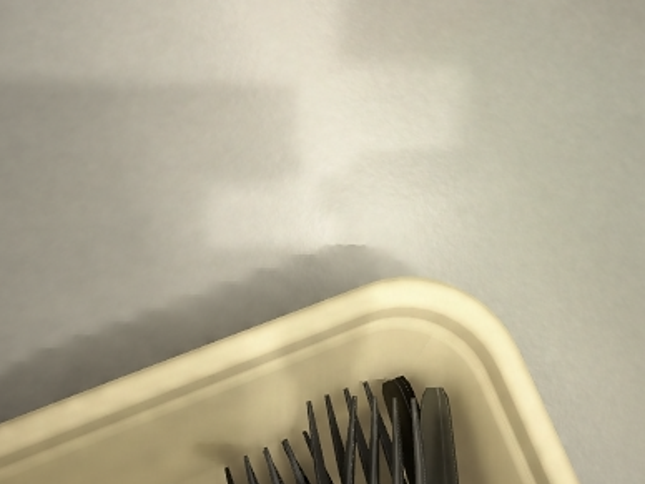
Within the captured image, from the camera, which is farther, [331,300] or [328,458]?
[328,458]

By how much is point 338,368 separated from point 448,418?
0.091 feet

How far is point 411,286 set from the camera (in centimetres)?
15.4

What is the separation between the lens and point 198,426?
0.16 metres

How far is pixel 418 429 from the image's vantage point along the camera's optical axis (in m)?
0.16

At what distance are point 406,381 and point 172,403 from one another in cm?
5.5

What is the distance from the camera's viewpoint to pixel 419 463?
15.9 centimetres

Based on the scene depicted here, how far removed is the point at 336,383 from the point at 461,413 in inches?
1.20

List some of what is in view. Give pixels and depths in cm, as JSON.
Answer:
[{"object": "black plastic utensil", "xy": [434, 398], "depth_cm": 16.2}]

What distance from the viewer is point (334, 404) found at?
183 millimetres

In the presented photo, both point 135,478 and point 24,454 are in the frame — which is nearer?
point 24,454

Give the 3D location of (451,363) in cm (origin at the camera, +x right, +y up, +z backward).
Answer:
(3.0, -2.8, -16.3)

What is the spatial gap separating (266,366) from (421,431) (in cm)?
3.8

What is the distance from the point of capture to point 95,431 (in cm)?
15.0

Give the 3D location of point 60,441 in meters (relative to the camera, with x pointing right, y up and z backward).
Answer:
(-0.051, -0.039, -0.147)

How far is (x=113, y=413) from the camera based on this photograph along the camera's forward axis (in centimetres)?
14.6

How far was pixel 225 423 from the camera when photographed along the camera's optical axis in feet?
0.55
